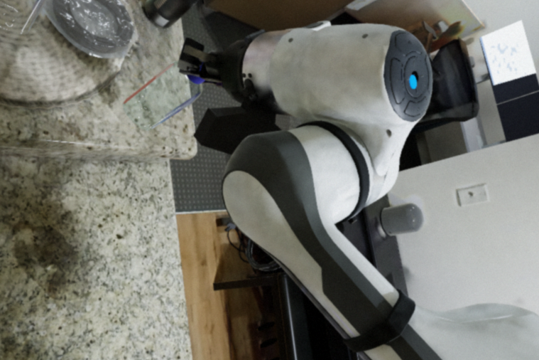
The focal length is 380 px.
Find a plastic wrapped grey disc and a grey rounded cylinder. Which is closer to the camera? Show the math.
Plastic wrapped grey disc: pixel (92, 4), depth ~ 66.8 cm
Grey rounded cylinder: pixel (395, 219), depth ~ 162.4 cm
Compare the depths: 66.8 < 162.4
Closer to the camera: plastic wrapped grey disc
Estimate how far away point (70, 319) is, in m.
0.659
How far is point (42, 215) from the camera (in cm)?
66.4
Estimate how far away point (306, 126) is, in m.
0.340
